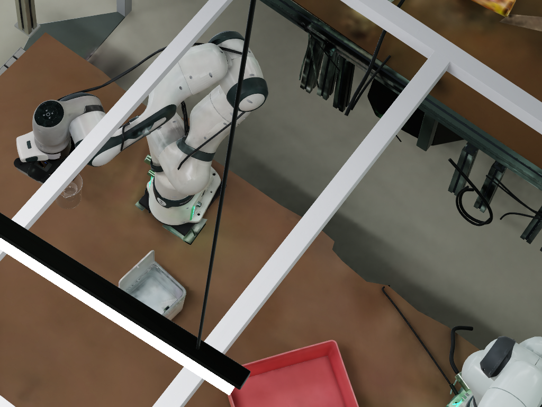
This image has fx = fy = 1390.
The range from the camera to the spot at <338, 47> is 4.3m.
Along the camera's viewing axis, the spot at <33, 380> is 3.7m out.
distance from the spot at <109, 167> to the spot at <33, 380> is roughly 0.7m
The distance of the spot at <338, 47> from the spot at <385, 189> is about 0.8m.
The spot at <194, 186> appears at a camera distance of 3.6m.
